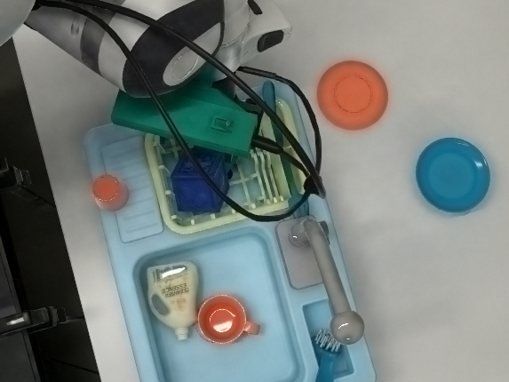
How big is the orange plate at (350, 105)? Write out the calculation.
Real size ≈ 9.8 cm
Edges: (316, 95), (388, 95)
Apparent size = 388 - 316 = 72 px
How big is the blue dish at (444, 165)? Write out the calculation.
Real size ≈ 9.8 cm
Edges: (453, 137), (453, 212)
Apparent size = 212 - 137 = 75 px
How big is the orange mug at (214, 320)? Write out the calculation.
Real size ≈ 5.8 cm
Edges: (198, 325), (245, 313)
Apparent size = √((245 - 198)² + (325 - 313)²) = 49 px
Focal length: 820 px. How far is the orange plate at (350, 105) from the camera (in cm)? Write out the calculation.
Distance = focal length × real size / apparent size = 820 × 9.8 / 72 = 111.6 cm
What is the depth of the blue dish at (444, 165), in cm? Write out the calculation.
Distance = focal length × real size / apparent size = 820 × 9.8 / 75 = 107.1 cm
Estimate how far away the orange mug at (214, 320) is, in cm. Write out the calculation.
Distance = focal length × real size / apparent size = 820 × 5.8 / 49 = 97.1 cm
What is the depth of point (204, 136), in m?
0.74
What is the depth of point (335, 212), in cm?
108.2
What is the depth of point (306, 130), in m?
1.10
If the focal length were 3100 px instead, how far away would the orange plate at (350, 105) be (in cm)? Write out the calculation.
Distance = focal length × real size / apparent size = 3100 × 9.8 / 72 = 421.9 cm
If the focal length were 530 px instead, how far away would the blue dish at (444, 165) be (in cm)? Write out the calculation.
Distance = focal length × real size / apparent size = 530 × 9.8 / 75 = 69.3 cm
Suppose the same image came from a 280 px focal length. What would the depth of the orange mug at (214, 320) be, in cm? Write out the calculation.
Distance = focal length × real size / apparent size = 280 × 5.8 / 49 = 33.1 cm
